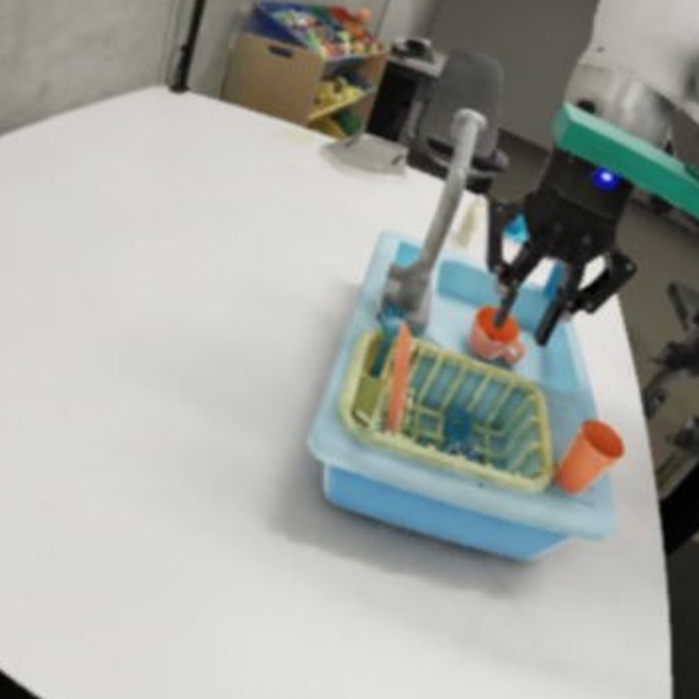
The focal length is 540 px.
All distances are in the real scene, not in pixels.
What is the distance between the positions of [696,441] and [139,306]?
729mm

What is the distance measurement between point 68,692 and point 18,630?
0.058 meters

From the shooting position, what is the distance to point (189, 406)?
0.500m

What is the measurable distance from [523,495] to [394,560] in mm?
125

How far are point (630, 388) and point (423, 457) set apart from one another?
52.8cm

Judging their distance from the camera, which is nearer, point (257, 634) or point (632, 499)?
point (257, 634)

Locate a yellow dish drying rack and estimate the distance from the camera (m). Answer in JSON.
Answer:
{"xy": [366, 394], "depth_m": 0.456}

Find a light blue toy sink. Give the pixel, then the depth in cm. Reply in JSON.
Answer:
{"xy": [336, 451], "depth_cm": 38.5}

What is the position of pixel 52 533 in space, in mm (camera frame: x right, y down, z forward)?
(-232, 143, 359)

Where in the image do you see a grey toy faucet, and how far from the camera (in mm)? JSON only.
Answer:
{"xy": [416, 296], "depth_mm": 505}

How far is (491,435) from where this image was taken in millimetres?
523

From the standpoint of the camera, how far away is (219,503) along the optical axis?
43.0cm

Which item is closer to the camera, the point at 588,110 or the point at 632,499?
the point at 588,110

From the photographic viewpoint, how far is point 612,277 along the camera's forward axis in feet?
1.322

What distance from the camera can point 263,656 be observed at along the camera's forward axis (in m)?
0.341

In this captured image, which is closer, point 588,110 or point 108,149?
point 588,110

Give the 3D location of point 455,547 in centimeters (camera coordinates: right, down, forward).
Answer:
(9.7, 18.0, 46.1)

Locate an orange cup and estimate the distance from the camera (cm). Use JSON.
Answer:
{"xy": [590, 451], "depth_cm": 37.3}

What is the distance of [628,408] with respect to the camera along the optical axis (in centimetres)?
71.3

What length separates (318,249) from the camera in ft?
2.598

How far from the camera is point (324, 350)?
0.619 metres
